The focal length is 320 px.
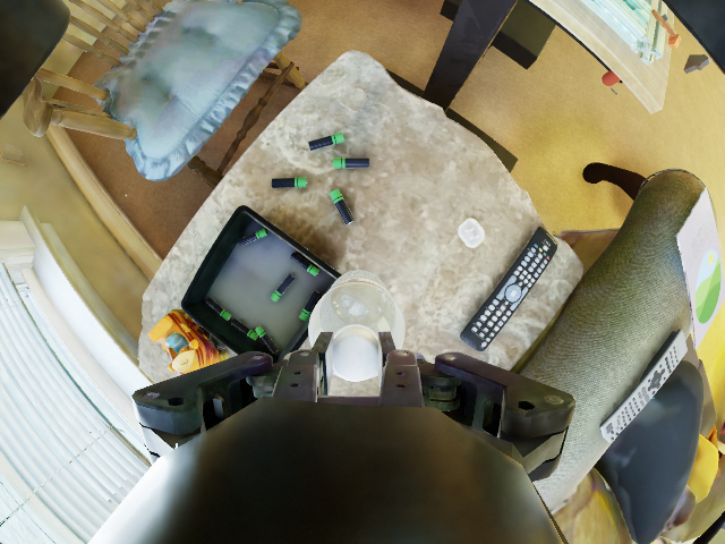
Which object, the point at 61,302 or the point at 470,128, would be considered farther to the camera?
the point at 470,128

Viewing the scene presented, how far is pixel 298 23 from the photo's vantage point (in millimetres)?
521

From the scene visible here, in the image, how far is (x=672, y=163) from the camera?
0.984 metres

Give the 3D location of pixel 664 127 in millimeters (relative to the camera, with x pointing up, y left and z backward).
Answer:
(737, -1541, -967)

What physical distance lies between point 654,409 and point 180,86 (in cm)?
112.8

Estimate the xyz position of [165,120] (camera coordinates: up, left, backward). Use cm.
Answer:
(31.0, 40.3, -51.2)

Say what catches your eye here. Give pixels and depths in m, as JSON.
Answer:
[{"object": "rocking chair", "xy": [105, 126], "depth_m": 0.419}, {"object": "window blind", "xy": [80, 493], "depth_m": 0.238}, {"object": "black remote", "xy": [523, 273], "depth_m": 0.416}, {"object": "silver remote", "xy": [647, 384], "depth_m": 0.293}, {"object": "black tray", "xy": [252, 265], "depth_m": 0.430}, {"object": "blue chair cushion", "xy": [190, 76], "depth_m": 0.509}]

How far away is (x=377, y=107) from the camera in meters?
0.418

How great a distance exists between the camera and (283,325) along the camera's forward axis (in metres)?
0.438

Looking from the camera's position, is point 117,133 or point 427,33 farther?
point 427,33

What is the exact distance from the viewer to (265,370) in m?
0.113

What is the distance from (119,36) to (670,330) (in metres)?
2.130

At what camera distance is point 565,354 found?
0.386 m

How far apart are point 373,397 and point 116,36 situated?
1881 mm

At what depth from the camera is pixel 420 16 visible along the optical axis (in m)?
0.932

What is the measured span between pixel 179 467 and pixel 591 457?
523mm

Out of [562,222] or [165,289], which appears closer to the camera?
[165,289]

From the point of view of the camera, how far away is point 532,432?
0.069m
